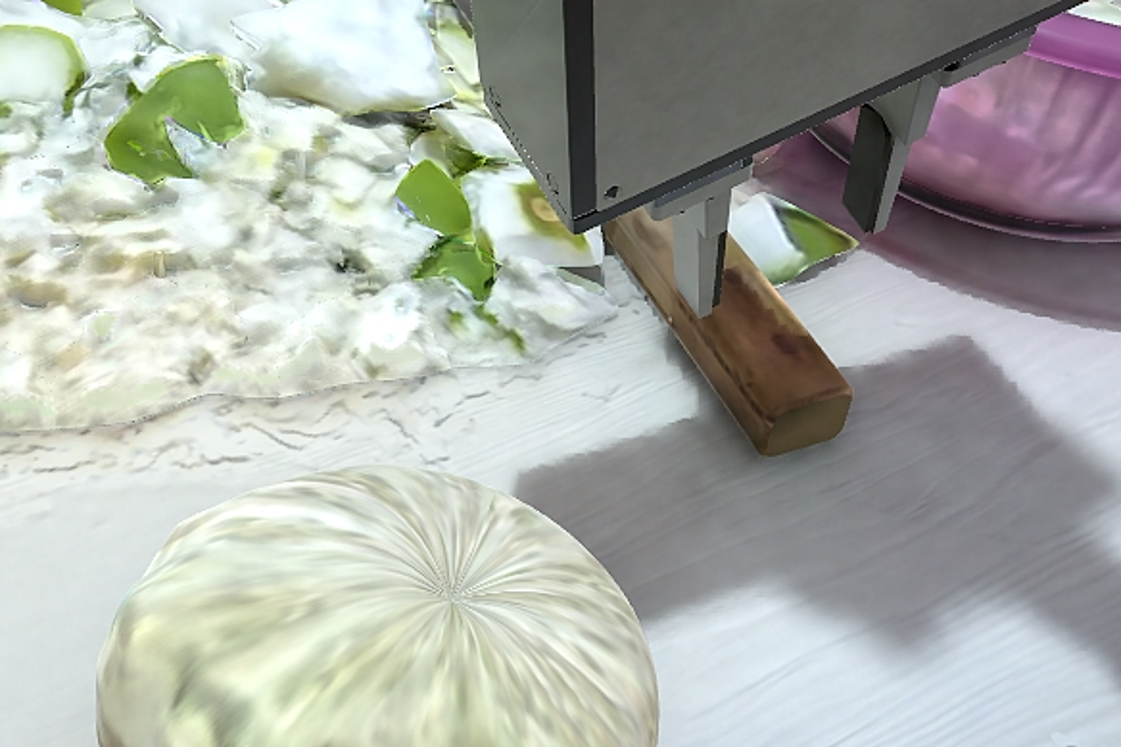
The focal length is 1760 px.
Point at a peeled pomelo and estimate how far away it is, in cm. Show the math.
Pixel: (477, 663)
Edge pixels: (95, 693), (658, 693)
Size in pixels = 658 - 95 = 563 px
Actual size ~ 11.7 cm
Depth = focal length * actual size / size in pixels = 1760 * 11.7 / 563 = 36.6 cm
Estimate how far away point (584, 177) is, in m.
0.37
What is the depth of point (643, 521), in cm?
50.6
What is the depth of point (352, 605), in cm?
35.5
